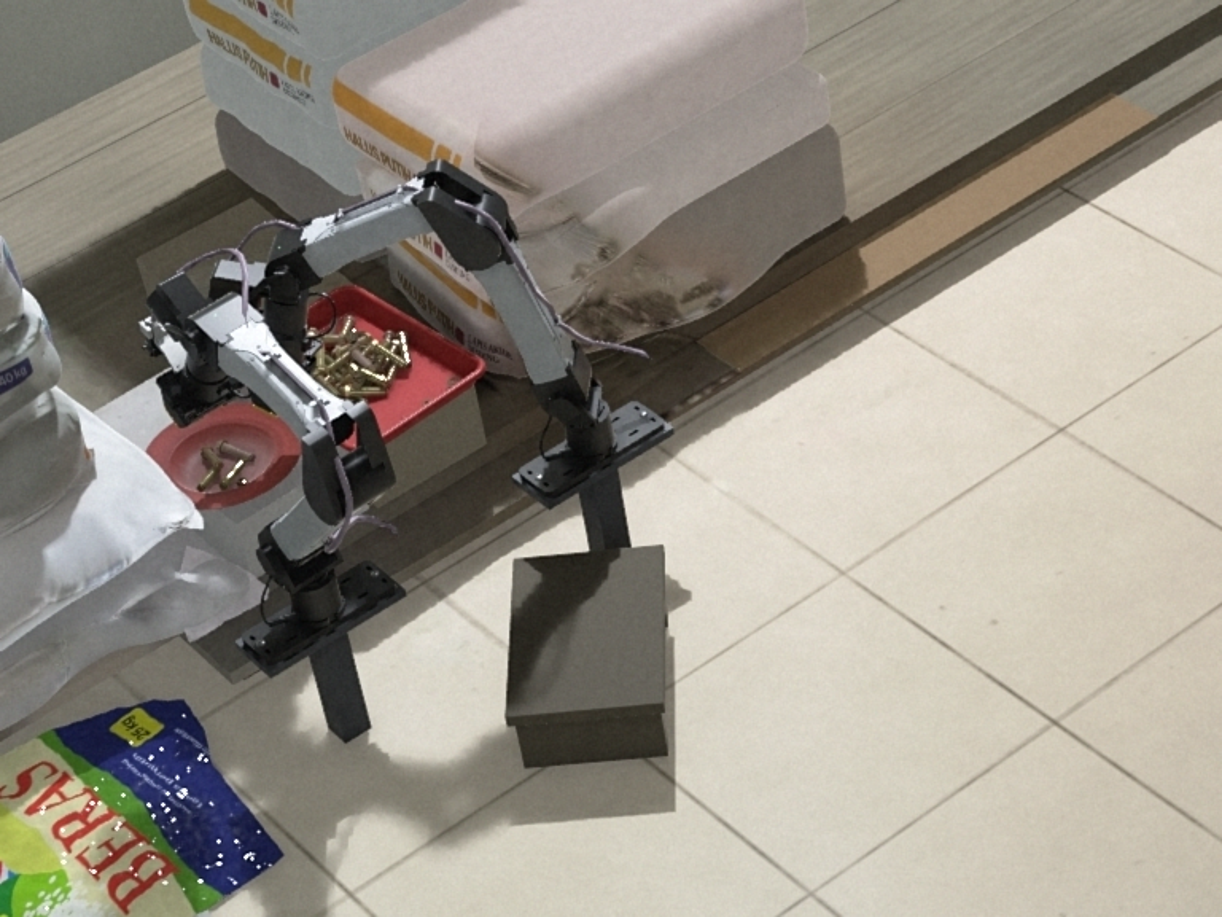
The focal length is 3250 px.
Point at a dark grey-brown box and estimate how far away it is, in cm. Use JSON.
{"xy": [557, 698], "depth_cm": 406.6}
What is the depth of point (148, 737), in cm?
424.6
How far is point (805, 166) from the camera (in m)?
4.662
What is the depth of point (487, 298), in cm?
443.1
